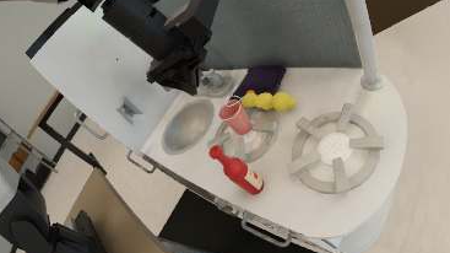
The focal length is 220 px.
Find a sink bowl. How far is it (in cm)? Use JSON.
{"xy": [186, 135], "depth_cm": 58.1}
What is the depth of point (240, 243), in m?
0.77
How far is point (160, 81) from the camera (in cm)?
32.5
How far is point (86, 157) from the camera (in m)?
1.71
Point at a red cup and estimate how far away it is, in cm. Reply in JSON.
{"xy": [242, 128], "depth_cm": 37.7}
